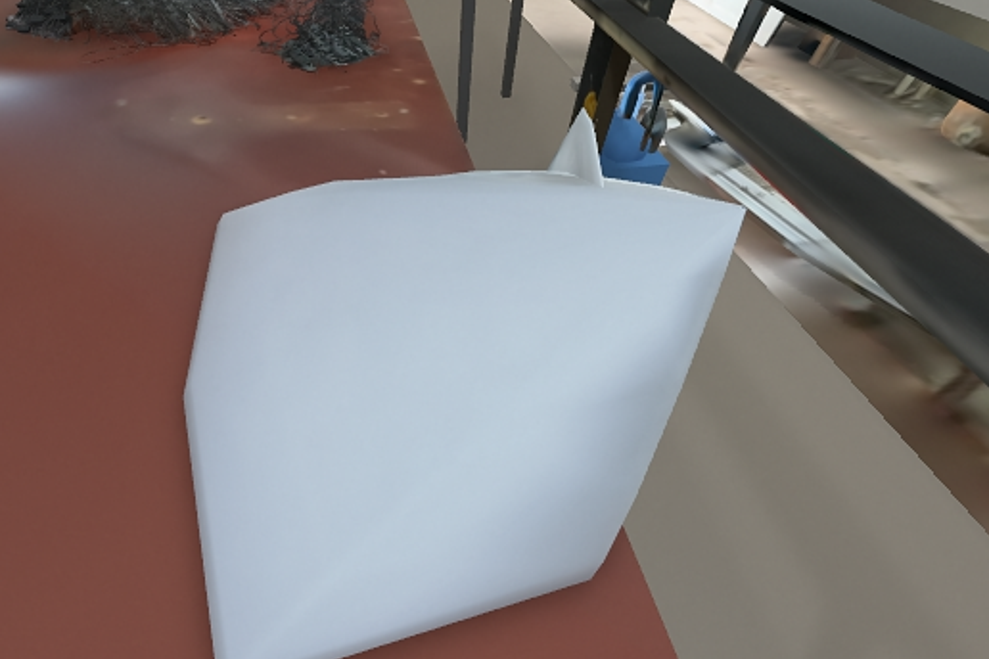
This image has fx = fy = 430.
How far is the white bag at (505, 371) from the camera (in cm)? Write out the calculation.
Actual size ≈ 23.2 cm
Opposite edges: (192, 462), (708, 313)
Apparent size = √((708 - 192)² + (462 - 313)²) = 537 px
Distance from the camera = focal length × actual size / apparent size = 430 × 23.2 / 537 = 18.6 cm
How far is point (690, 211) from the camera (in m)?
0.215
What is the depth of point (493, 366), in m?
0.175
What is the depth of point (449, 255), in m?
0.213
